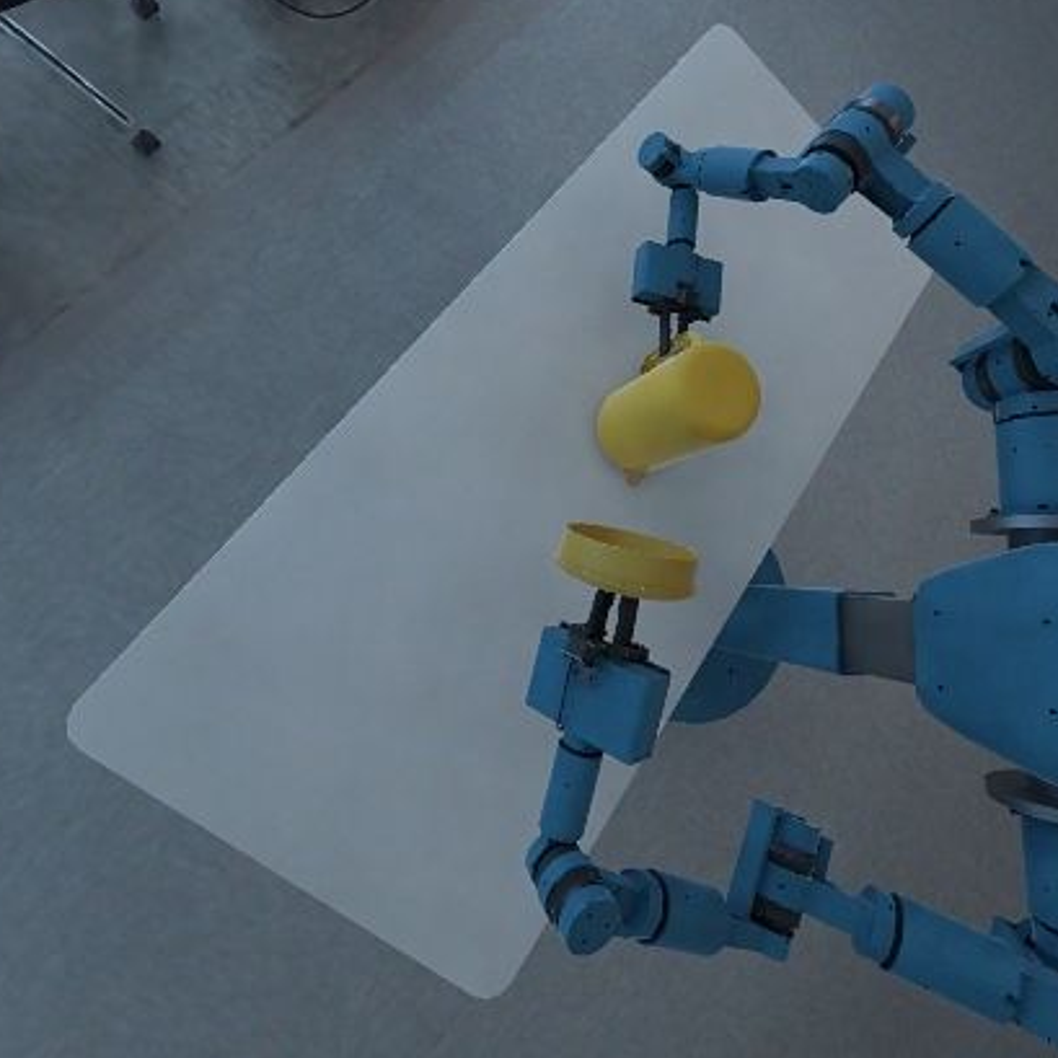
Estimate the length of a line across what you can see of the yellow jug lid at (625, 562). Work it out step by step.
Actual span ≈ 13.6 cm
Opposite edges: (558, 546), (695, 580)
Span in the image = √((695 - 558)² + (580 - 546)²) = 141 px
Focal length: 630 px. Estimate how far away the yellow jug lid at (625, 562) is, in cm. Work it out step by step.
Depth = focal length × actual span / span in the image = 630 × 13.6 / 141 = 60.8 cm
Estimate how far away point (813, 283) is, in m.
1.27
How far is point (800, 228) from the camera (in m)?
1.28
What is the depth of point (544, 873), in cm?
60.7
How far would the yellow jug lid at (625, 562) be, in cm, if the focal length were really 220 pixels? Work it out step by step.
Depth = focal length × actual span / span in the image = 220 × 13.6 / 141 = 21.2 cm
